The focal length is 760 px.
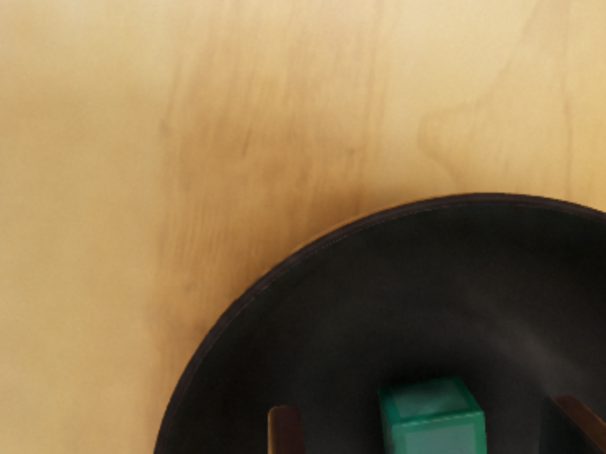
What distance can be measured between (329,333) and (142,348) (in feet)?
0.208

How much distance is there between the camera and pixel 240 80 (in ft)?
0.788

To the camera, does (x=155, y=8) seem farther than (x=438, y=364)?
No

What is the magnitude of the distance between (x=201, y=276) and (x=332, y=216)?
0.048 metres

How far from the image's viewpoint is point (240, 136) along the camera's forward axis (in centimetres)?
24.4

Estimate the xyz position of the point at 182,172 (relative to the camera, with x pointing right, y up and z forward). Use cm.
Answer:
(-3.9, 1.7, 24.5)

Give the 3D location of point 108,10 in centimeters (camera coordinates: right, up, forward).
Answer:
(-5.9, 6.5, 23.4)

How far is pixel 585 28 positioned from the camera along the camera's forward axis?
243 millimetres

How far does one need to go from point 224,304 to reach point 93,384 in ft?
0.174

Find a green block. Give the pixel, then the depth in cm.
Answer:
(417, 448), 22.9 cm

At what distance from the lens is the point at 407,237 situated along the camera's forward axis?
0.233 m

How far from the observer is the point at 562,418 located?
0.150m

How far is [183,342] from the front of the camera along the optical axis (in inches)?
10.07

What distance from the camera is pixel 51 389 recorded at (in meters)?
0.256

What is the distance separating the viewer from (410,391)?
0.248 metres

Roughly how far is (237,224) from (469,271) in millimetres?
77
